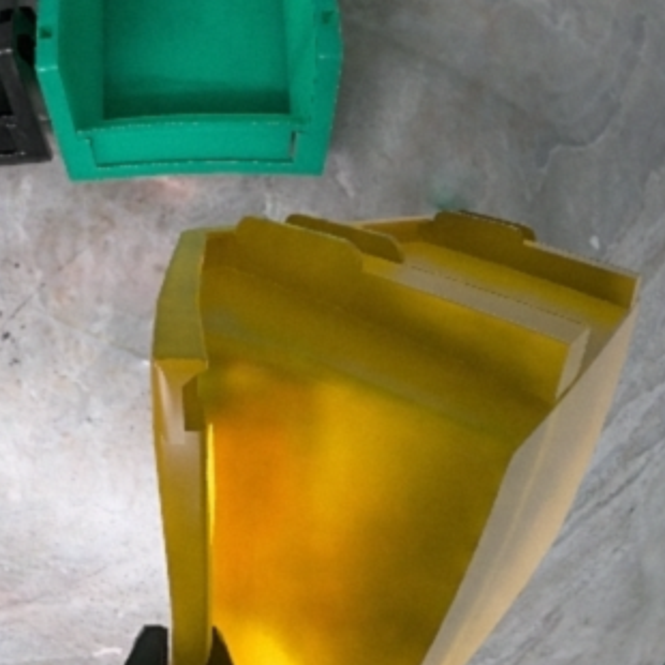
**Tell me the distance from the viewpoint to the yellow bin at (x=365, y=492).
1. 7.4 cm
2. 14.7 cm
3. 29.1 cm**
1. 7.4 cm

**The spot at pixel (x=217, y=610) — depth?
1. 6.2 cm
2. 9.7 cm
3. 4.0 cm
4. 15.1 cm**
2. 9.7 cm

**Which is closest to the camera between the green bin at (x=215, y=5) and the spot at pixel (x=552, y=213)?
1. the spot at pixel (x=552, y=213)
2. the green bin at (x=215, y=5)**
2. the green bin at (x=215, y=5)

**how far away is the spot at pixel (x=247, y=614) from the camera in this shot
1. 18.4 cm
2. 9.5 cm**
2. 9.5 cm

**Is the spot at pixel (x=297, y=172) nearer the camera than the spot at pixel (x=599, y=166), or is it the reverse?
1. the spot at pixel (x=599, y=166)
2. the spot at pixel (x=297, y=172)**
2. the spot at pixel (x=297, y=172)

**Between the spot at pixel (x=397, y=481) and the yellow bin at (x=365, y=492), what's the distance (cm)?**
0.6 cm

